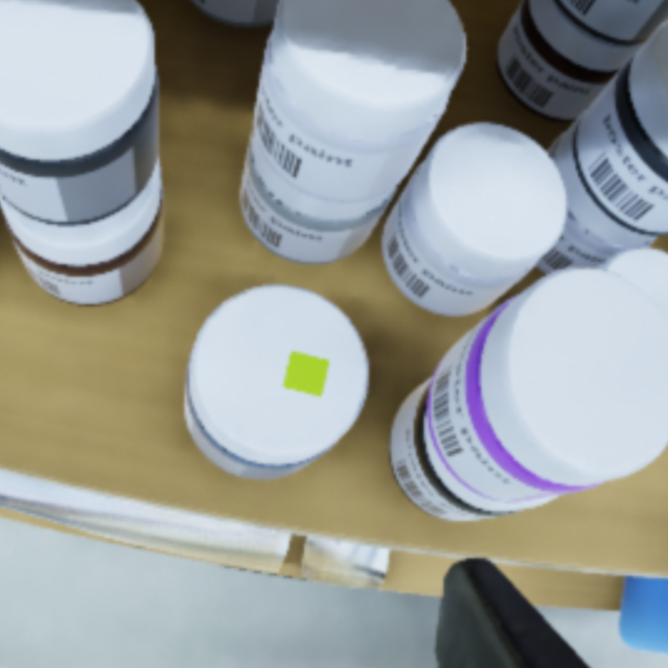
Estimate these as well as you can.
From where the picture was taken, the spot at pixel (419, 225) is about 240 mm away.
From where the picture was taken, the paint jar at (58, 195) is about 186 mm away.
From where the picture was taken, the spot at pixel (567, 439) is about 161 mm away.
